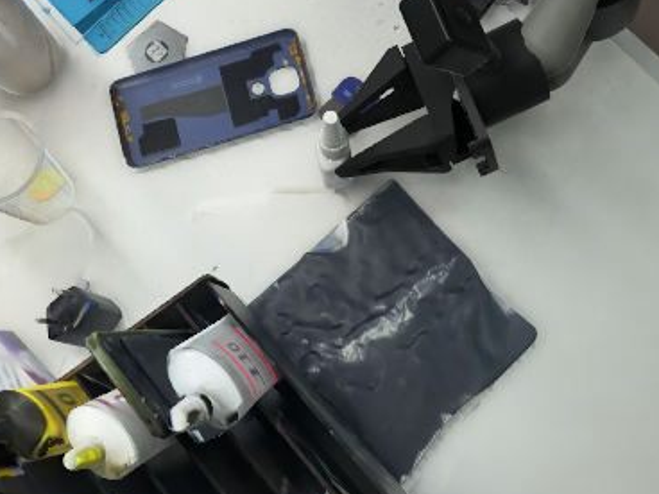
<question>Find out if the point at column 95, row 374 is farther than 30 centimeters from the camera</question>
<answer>Yes.</answer>
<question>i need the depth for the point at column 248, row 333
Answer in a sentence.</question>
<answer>From where the picture was taken, the point at column 248, row 333 is about 42.7 centimeters away.</answer>
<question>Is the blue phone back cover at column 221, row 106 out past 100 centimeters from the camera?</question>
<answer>No.</answer>
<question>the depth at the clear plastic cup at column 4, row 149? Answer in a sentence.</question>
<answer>The clear plastic cup at column 4, row 149 lies at roughly 50.4 centimeters from the camera.</answer>
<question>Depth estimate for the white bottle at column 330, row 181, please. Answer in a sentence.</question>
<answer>Measured from the camera, the white bottle at column 330, row 181 is 48.7 centimeters away.</answer>
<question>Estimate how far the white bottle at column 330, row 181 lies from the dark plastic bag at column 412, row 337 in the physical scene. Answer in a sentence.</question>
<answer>The distance of the dark plastic bag at column 412, row 337 from the white bottle at column 330, row 181 is about 12.8 centimeters.</answer>
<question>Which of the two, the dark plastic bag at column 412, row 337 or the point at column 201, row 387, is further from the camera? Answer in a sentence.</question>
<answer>Between the point at column 201, row 387 and the dark plastic bag at column 412, row 337, the one that lies farther from the camera is the dark plastic bag at column 412, row 337.</answer>
